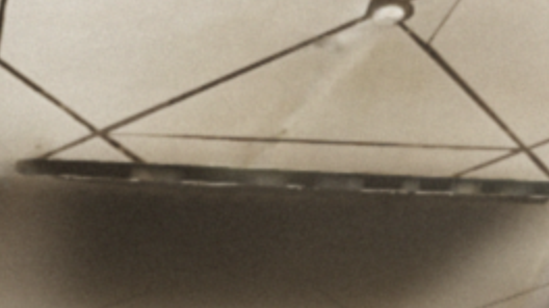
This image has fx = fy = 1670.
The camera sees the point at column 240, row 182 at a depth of 168cm.
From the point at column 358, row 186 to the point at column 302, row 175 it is 7cm.
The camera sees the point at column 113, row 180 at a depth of 165cm.
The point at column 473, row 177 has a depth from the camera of 173cm.
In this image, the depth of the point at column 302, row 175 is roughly 168cm.
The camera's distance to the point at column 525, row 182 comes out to 175cm.
